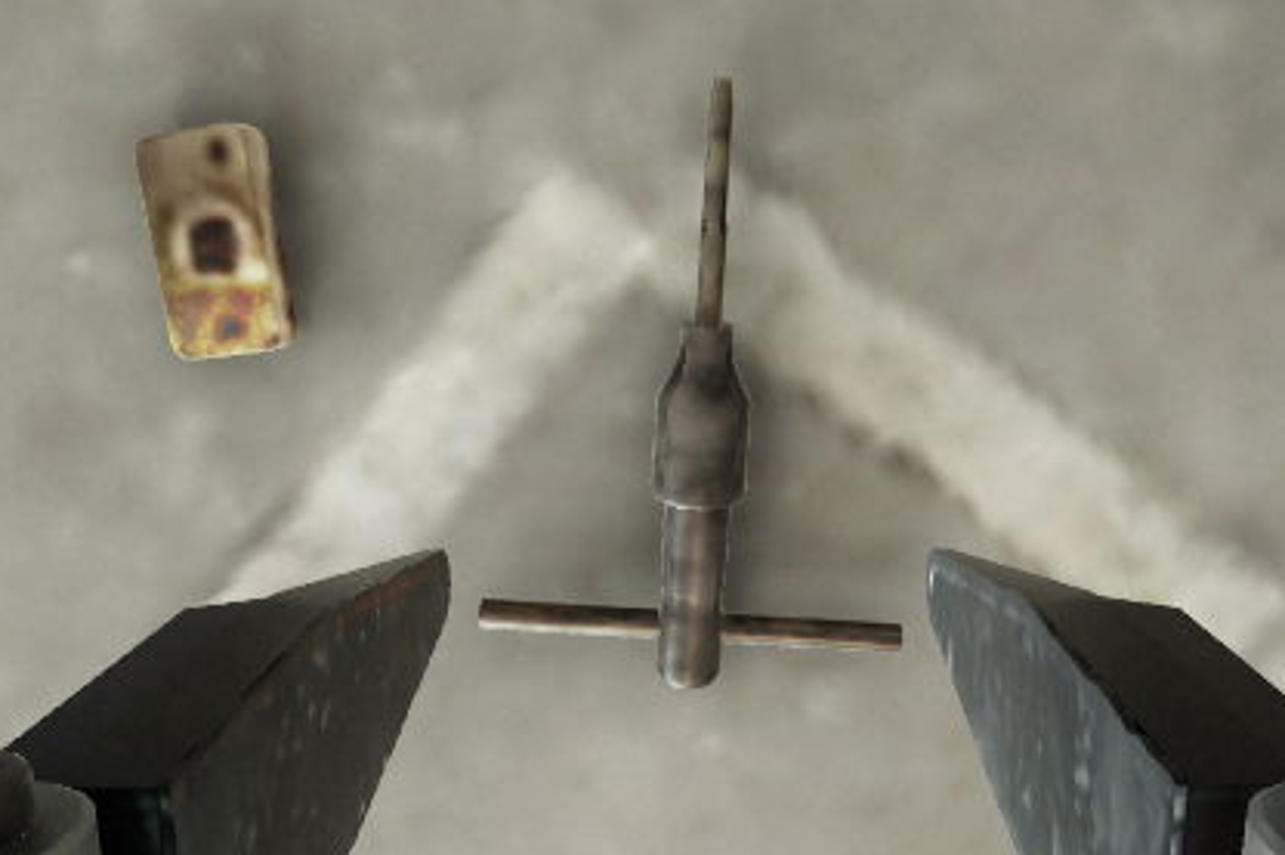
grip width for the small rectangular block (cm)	2.1
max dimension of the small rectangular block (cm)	3.9
